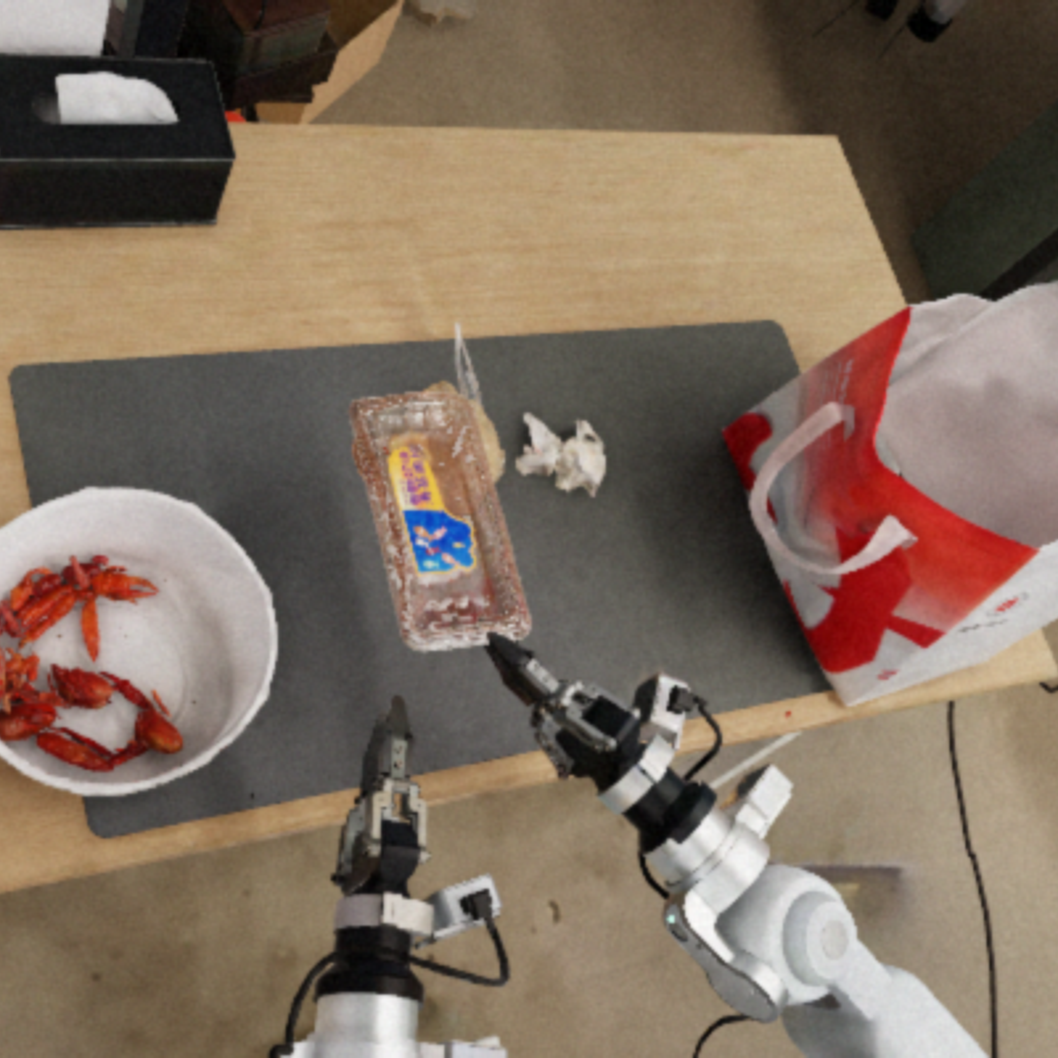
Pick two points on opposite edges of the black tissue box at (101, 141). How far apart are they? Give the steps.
Actual span ≈ 14.4 cm
Endpoints: (101, 56), (101, 226)
Span in the image = 226 - 56 = 170 px
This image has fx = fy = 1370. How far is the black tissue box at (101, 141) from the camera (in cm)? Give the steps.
Depth = focal length * actual span / span in the image = 1370 * 14.4 / 170 = 116.0 cm
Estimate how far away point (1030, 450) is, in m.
1.32
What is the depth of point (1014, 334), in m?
1.29
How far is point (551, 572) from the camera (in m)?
1.24
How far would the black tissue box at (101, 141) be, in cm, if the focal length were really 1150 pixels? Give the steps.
Depth = focal length * actual span / span in the image = 1150 * 14.4 / 170 = 97.4 cm
